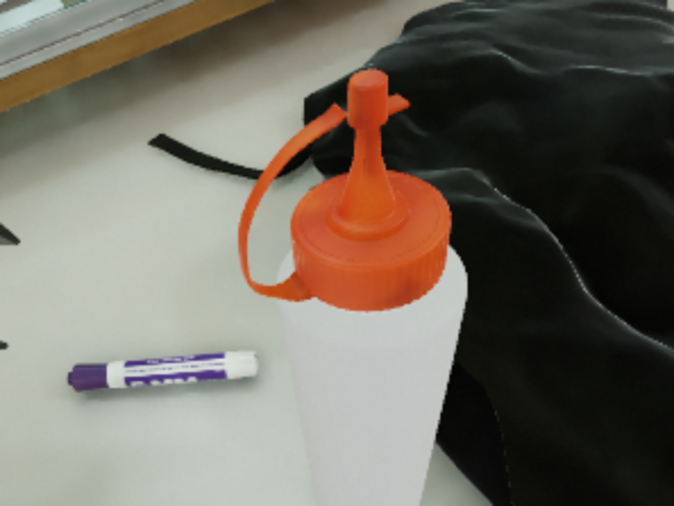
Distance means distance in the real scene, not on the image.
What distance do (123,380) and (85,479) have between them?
6.2 cm

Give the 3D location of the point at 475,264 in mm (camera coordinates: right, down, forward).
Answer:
(56, 8, 282)

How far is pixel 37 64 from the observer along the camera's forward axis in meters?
0.433

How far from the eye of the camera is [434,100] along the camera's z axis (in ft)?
1.528

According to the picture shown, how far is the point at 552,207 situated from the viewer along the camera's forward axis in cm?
35.2

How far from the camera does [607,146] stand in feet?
1.210

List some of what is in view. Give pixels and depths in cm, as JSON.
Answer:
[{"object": "marker", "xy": [191, 366], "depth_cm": 30.2}, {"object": "squeeze bottle", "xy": [393, 391], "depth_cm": 16.2}]

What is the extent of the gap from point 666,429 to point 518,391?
4.8cm

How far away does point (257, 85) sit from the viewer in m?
0.580

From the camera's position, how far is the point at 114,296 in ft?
1.199

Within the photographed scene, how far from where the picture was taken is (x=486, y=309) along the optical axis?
0.259 meters

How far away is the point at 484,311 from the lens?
0.258m

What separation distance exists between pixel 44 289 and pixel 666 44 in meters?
0.507

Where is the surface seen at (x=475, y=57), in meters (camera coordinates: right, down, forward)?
(0.091, -0.150, 0.484)
